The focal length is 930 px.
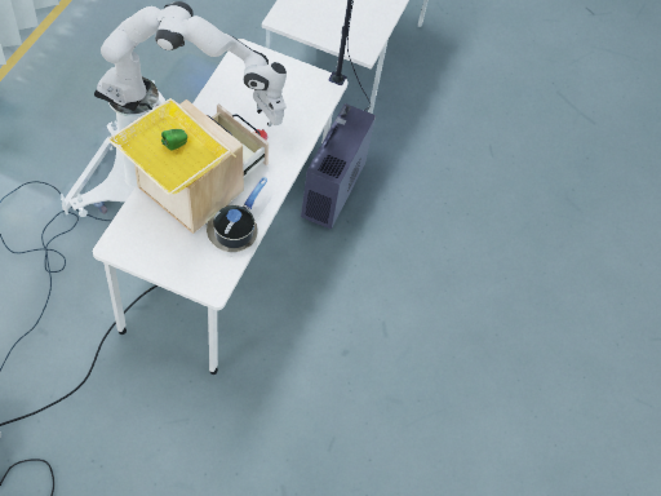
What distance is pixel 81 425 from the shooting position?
166.33 inches

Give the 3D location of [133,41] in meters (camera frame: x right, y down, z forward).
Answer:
(-0.849, -0.888, 4.004)

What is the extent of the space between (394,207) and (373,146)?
1.391 feet

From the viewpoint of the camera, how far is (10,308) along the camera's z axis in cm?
450.2

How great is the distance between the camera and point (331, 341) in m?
4.578

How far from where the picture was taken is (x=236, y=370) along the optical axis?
4.447m

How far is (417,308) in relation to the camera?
4729 mm

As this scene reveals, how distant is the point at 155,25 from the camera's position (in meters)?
3.801

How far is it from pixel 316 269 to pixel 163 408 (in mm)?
1066

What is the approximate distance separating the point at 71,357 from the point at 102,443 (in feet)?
1.525

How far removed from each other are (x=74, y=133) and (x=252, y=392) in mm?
1813

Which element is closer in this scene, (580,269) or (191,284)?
(191,284)

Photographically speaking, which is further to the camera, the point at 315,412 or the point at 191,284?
the point at 315,412

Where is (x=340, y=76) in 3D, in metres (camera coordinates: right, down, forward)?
(0.047, -0.823, 4.465)

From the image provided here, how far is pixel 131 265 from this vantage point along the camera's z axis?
12.580 ft

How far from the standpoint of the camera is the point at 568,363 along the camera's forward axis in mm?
4645

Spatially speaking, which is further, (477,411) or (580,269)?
(580,269)

